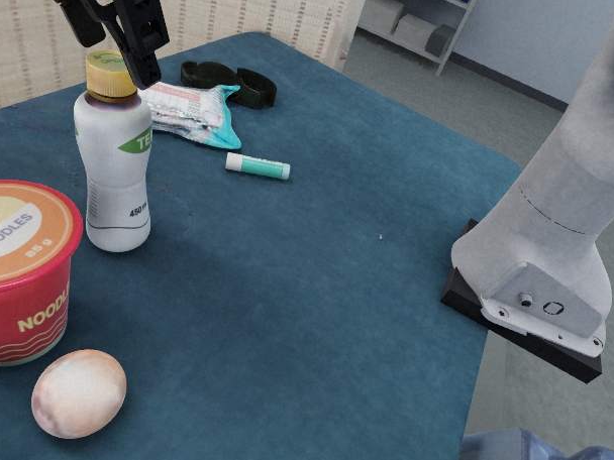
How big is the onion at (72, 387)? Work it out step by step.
Physical size ≈ 6.1 cm
Endpoints: (50, 365), (107, 423)
Size in pixels = √((107 − 50)² + (423 − 365)²) = 81 px
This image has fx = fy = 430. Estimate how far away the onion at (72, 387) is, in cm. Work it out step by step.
Distance = focal length × physical size / size in pixels = 430 × 6.1 / 81 = 32.4 cm
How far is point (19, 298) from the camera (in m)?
0.303
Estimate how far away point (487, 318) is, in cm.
53.1
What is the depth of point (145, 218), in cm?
46.7
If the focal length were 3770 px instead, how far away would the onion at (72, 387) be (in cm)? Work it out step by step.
Distance = focal length × physical size / size in pixels = 3770 × 6.1 / 81 = 283.9 cm
